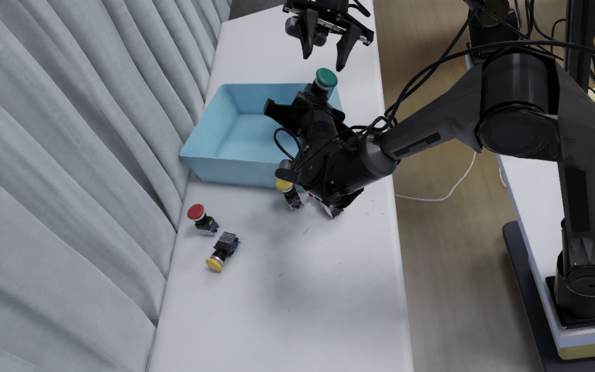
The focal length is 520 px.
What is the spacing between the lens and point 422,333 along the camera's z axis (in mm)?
1600

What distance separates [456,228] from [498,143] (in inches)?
53.36

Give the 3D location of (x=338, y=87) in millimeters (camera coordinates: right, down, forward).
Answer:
(101, -242, 1288)

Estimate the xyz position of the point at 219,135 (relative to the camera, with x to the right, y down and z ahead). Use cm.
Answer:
(-19.0, -12.5, 128.7)

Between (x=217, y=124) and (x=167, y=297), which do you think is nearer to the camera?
(x=167, y=297)

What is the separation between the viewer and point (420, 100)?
222.1 centimetres

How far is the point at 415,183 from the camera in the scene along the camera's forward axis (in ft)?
6.432

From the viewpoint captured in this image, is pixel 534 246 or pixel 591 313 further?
pixel 534 246

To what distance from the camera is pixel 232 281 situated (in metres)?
1.030

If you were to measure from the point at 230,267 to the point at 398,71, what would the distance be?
160.8 centimetres

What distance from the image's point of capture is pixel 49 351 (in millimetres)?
759

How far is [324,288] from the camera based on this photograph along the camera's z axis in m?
0.950

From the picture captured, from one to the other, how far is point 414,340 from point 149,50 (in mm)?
1124

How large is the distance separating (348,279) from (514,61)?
544 millimetres

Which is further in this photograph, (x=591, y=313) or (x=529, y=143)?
(x=591, y=313)

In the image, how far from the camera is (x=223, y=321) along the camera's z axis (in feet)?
3.211

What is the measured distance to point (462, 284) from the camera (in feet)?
5.430
